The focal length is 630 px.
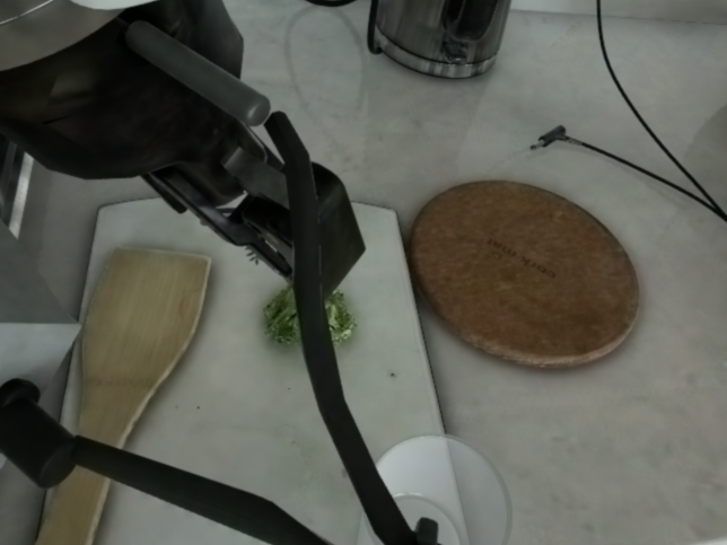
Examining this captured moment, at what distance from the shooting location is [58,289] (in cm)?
41.9

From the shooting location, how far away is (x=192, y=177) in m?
0.213

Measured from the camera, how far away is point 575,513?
0.362 metres

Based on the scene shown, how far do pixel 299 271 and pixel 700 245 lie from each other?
51.0 cm

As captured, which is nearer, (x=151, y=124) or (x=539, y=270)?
(x=151, y=124)

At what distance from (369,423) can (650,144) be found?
17.23 inches

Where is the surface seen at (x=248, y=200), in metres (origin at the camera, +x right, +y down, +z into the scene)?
(-0.043, -0.027, 0.244)

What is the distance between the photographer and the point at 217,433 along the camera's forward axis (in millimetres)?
359

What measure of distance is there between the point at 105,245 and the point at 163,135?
11.20 inches

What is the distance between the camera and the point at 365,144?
55.7 centimetres

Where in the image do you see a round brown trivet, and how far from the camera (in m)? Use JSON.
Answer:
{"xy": [579, 286], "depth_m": 0.468}

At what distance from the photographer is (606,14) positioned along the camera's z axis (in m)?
0.795

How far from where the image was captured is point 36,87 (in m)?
0.149

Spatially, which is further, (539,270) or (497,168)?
(497,168)

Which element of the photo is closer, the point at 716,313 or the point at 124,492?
the point at 124,492

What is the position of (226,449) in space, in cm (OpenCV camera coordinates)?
(-7.4, 9.8, 35.3)

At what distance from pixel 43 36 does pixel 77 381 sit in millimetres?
280

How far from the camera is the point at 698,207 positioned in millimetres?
567
